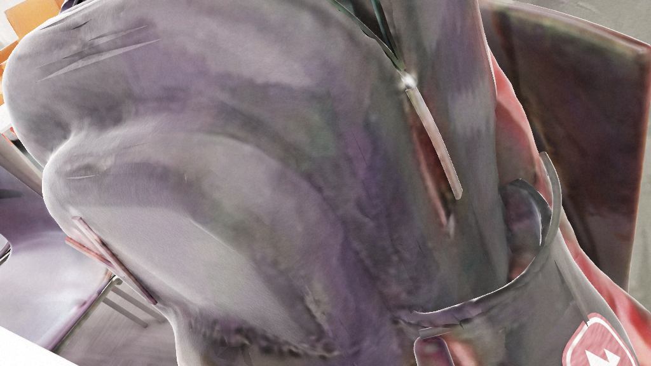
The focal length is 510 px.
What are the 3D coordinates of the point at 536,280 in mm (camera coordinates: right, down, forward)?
(118, 54, 283)

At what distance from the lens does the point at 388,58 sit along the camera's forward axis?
240 millimetres

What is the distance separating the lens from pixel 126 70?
255mm

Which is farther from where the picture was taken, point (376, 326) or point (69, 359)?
point (69, 359)

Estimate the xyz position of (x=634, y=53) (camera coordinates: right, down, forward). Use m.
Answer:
(0.167, -0.070, 0.274)

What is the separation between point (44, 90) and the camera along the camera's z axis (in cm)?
29.3

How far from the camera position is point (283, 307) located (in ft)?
0.86

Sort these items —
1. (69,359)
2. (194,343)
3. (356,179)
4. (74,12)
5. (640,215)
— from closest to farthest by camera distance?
(356,179) → (74,12) → (194,343) → (640,215) → (69,359)

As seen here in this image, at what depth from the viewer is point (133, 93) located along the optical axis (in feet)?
0.88

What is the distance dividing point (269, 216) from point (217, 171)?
3.1 centimetres

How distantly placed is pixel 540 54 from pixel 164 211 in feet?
0.84

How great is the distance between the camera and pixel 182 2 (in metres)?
0.21

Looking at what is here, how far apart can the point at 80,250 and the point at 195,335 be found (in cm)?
9.8

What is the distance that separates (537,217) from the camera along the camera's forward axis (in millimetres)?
330

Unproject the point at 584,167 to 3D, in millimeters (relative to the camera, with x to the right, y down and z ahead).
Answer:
(189, -11, 371)

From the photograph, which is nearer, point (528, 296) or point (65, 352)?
point (528, 296)

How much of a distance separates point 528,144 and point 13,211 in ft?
3.65

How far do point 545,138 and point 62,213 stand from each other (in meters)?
0.34

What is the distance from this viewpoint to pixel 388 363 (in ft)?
1.00

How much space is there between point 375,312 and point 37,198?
0.93 meters

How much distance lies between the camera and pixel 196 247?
263 millimetres

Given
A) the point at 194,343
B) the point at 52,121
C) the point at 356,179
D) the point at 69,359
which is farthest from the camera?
the point at 69,359

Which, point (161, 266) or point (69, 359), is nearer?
point (161, 266)
